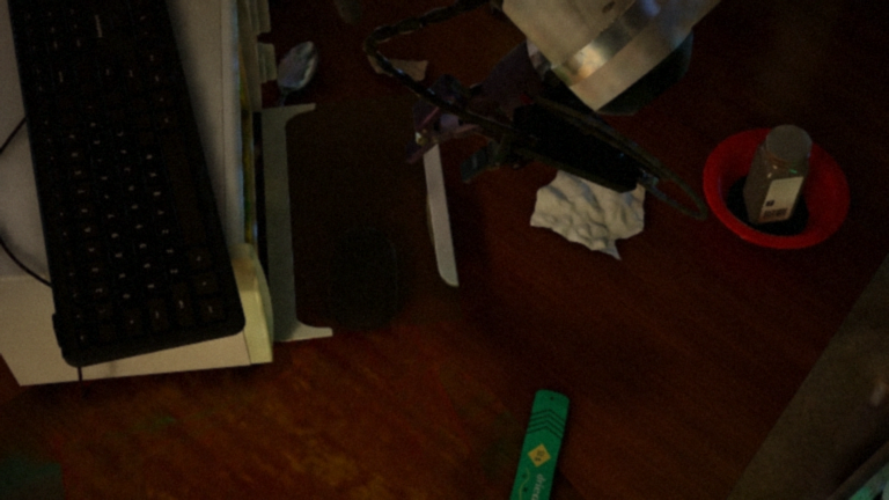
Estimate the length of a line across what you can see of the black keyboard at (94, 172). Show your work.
Real size ≈ 13.7 cm
Opposite edges: (36, 185), (203, 150)
Apparent size = √((203 - 36)² + (185 - 150)²) = 171 px
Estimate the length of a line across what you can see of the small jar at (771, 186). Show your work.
Real size ≈ 5.6 cm
Opposite edges: (746, 177), (799, 197)
Apparent size = √((799 - 746)² + (197 - 177)²) = 57 px
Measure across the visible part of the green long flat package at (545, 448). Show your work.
Real size ≈ 3.3 cm
Opposite edges: (523, 443), (558, 452)
Apparent size = √((558 - 523)² + (452 - 443)²) = 36 px
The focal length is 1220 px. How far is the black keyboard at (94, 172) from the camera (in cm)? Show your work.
Distance = focal length · real size / apparent size = 1220 · 13.7 / 171 = 97.7 cm
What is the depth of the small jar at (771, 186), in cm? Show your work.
Distance = focal length · real size / apparent size = 1220 · 5.6 / 57 = 119.9 cm
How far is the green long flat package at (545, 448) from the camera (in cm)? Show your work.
Distance = focal length · real size / apparent size = 1220 · 3.3 / 36 = 111.8 cm
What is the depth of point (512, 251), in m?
1.232
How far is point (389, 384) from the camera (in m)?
1.149
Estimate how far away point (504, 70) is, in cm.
105.6
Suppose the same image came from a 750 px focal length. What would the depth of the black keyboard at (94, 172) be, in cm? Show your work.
Distance = focal length · real size / apparent size = 750 · 13.7 / 171 = 60.1 cm
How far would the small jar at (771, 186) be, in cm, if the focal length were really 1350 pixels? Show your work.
Distance = focal length · real size / apparent size = 1350 · 5.6 / 57 = 132.6 cm
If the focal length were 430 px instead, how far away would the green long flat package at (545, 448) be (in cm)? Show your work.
Distance = focal length · real size / apparent size = 430 · 3.3 / 36 = 39.4 cm
